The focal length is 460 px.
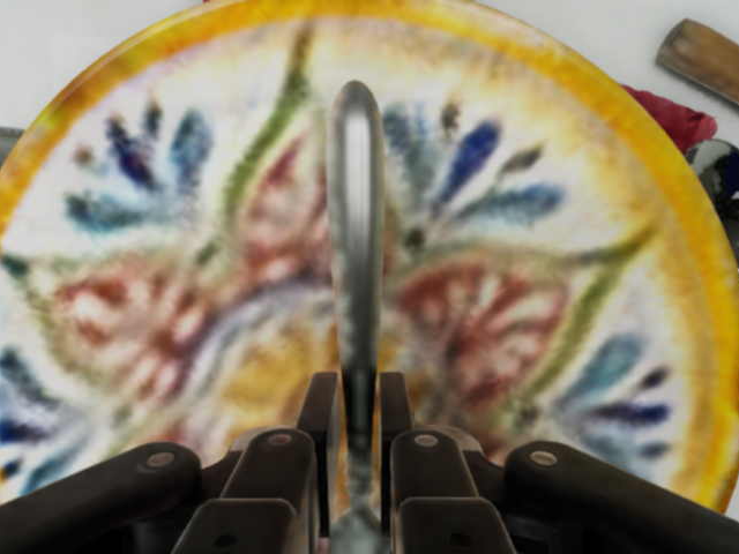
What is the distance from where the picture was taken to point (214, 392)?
0.175m

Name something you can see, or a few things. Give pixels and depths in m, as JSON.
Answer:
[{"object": "silver cutlery handle", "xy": [365, 216], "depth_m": 0.111}]

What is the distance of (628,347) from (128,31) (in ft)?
0.696

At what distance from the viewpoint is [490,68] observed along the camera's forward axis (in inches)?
5.59

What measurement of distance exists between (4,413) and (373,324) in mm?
150

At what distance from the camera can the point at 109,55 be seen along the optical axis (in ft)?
0.468

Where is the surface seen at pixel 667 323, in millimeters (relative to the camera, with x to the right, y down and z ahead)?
(99, 15, 154)

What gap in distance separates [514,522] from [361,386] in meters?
0.055

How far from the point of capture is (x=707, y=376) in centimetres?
15.2

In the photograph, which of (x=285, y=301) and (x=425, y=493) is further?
(x=285, y=301)

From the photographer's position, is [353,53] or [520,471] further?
[353,53]

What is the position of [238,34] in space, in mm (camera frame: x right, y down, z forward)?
(-40, -75, 142)

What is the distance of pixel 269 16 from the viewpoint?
140 millimetres

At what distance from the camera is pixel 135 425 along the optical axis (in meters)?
0.178

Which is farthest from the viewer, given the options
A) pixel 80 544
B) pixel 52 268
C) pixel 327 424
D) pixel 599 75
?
pixel 52 268

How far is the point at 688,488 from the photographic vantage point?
159 millimetres

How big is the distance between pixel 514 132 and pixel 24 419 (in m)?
0.202

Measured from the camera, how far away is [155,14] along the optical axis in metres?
0.171
